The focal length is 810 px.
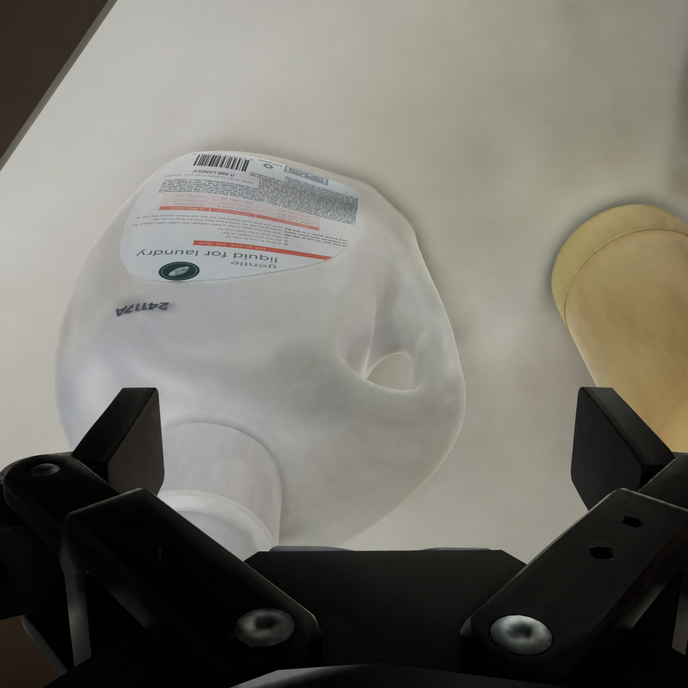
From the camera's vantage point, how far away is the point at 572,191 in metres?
0.49

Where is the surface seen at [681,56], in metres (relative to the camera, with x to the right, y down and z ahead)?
(0.190, -0.162, 0.454)

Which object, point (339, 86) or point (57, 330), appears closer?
point (339, 86)

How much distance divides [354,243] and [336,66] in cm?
12.2

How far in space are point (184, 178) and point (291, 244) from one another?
8.0 centimetres

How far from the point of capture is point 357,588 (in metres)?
0.10

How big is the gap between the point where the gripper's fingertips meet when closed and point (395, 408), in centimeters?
14.4

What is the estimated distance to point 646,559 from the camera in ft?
0.30

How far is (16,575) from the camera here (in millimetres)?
120

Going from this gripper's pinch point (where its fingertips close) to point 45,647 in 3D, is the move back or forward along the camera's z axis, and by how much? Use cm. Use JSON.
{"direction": "back", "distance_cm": 6.2}

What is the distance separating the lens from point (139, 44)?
1.471ft

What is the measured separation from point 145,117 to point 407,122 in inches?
6.01

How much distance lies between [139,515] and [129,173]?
0.42m

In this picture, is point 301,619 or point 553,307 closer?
point 301,619

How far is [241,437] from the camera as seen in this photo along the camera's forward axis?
11.53 inches

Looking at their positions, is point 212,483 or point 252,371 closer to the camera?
point 212,483

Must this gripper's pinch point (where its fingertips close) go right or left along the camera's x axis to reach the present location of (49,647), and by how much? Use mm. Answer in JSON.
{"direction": "left", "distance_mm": 48}

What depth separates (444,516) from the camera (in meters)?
0.63

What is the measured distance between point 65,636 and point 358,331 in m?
0.25

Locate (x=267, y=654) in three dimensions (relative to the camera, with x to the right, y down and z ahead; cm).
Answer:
(-0.7, 2.9, 7.6)

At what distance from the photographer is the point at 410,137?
0.48 m

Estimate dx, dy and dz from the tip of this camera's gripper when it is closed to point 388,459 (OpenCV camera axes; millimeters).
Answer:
(13, 31, 137)

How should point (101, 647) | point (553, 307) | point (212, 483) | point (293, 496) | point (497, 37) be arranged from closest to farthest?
point (101, 647)
point (212, 483)
point (293, 496)
point (497, 37)
point (553, 307)

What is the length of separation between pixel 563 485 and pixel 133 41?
16.98 inches

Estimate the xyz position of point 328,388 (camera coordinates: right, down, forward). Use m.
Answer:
(-0.006, 0.018, 0.318)

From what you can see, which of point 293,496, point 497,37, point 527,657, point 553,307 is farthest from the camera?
point 553,307

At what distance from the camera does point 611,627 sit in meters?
0.08
